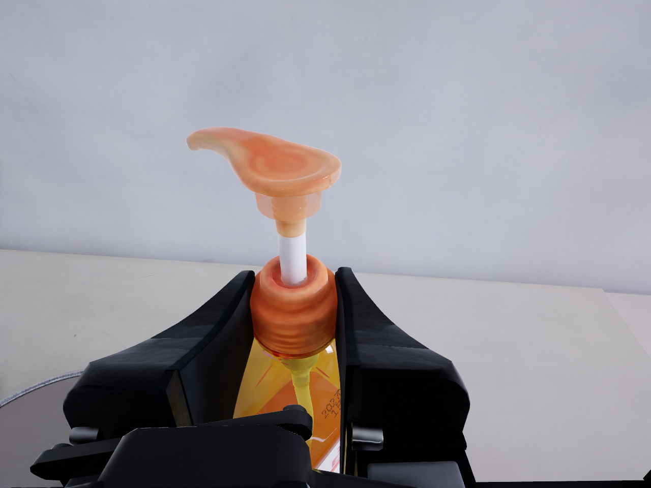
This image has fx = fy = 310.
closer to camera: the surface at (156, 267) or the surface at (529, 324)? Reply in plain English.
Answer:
Between the surface at (156, 267) and the surface at (529, 324), the lens is nearest to the surface at (529, 324).
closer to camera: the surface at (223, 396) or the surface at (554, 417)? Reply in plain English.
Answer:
Between the surface at (223, 396) and the surface at (554, 417), the lens is nearest to the surface at (223, 396).
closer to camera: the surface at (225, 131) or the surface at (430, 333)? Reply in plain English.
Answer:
Between the surface at (225, 131) and the surface at (430, 333), the lens is nearest to the surface at (225, 131).
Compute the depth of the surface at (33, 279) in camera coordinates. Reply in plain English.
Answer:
The distance from the camera to the surface at (33, 279) is 455 millimeters.
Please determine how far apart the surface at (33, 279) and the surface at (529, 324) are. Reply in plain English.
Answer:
The segment joining the surface at (33, 279) and the surface at (529, 324) has a length of 698 millimeters.
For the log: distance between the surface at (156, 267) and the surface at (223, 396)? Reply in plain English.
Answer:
The actual distance between the surface at (156, 267) and the surface at (223, 396) is close to 449 millimeters.
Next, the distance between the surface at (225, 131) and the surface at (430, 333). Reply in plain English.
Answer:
Going straight from the surface at (225, 131) to the surface at (430, 333) covers 374 millimeters.
